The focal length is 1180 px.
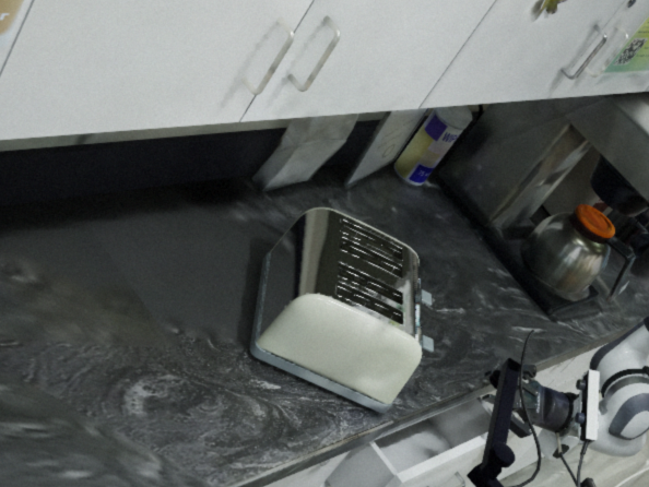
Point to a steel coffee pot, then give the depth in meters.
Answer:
(562, 264), 2.530 meters

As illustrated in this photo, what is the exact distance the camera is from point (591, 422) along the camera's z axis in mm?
2090

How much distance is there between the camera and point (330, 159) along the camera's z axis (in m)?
2.492

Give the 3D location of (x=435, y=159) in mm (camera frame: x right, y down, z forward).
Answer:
(244, -184, 2585)

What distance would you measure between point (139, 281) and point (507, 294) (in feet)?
2.952

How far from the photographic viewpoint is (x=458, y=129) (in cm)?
253.2

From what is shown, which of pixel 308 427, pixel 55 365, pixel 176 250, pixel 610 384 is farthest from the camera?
pixel 610 384

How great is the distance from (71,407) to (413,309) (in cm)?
60.1

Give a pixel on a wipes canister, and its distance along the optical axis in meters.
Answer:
(427, 150), 2.567 meters

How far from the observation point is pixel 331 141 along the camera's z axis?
2.313m

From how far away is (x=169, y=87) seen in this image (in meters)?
1.393

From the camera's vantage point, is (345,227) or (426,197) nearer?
(345,227)

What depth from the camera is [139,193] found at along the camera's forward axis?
2101 millimetres

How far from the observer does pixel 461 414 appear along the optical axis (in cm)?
232.8

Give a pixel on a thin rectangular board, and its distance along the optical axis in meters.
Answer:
[377,158], 2.532 meters

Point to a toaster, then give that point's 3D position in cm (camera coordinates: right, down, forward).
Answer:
[328,275], at (0.6, 5.2, 190.8)

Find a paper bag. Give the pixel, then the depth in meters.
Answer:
(292, 150), 2.230 meters

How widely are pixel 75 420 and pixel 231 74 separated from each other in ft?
1.819

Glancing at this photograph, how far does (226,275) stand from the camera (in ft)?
6.765

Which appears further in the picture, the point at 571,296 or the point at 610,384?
the point at 571,296

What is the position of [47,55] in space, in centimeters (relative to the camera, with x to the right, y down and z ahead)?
(-28.6, -19.5, 121.5)

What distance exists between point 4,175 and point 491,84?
2.623 feet
